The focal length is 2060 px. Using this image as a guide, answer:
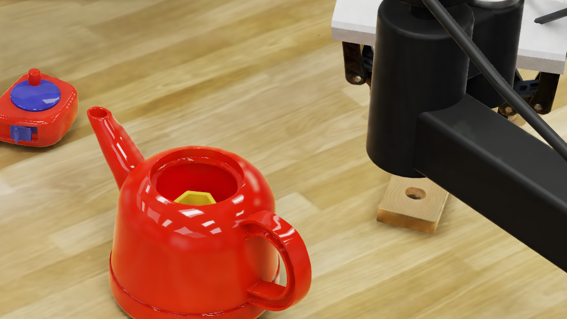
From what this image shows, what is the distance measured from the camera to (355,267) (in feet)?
4.45

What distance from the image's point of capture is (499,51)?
73.9 cm

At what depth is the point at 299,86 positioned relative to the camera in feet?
5.00

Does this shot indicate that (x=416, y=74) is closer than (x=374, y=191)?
Yes

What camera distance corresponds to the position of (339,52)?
61.50 inches

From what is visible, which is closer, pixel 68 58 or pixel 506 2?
pixel 506 2

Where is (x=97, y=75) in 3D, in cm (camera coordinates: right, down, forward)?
(-13.7, -6.2, 152.2)

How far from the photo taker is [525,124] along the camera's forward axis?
4.912 feet

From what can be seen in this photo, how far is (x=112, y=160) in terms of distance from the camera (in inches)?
52.07

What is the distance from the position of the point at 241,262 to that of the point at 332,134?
0.23 meters

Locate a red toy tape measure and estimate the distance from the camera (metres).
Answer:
(39,109), 1.432 metres

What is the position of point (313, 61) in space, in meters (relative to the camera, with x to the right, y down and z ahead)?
(0.023, -0.073, 1.551)

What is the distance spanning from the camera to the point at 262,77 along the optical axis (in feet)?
5.02

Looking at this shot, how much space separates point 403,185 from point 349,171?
0.05 m

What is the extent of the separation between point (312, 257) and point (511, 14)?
0.64 m

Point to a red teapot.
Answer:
(214, 247)

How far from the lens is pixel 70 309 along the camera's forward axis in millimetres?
1308

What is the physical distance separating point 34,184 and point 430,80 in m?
0.73
